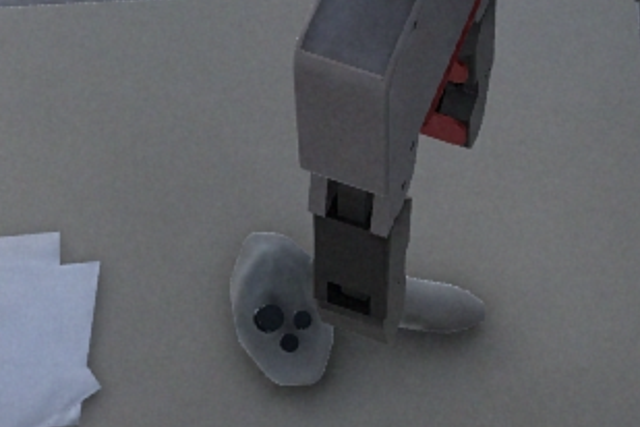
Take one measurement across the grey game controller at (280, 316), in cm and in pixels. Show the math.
Real size ≈ 9.4 cm
Opposite edges: (255, 232), (301, 385)
Size in pixels = √((301 - 255)² + (385 - 232)²) = 160 px
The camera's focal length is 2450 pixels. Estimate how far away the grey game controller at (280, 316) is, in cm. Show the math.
Distance = focal length · real size / size in pixels = 2450 · 9.4 / 160 = 143.9 cm
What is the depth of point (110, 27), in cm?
153.5
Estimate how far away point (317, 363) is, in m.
1.417
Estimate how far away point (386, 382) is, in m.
1.431
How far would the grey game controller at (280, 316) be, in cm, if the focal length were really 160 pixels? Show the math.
Distance = focal length · real size / size in pixels = 160 · 9.4 / 160 = 9.4 cm
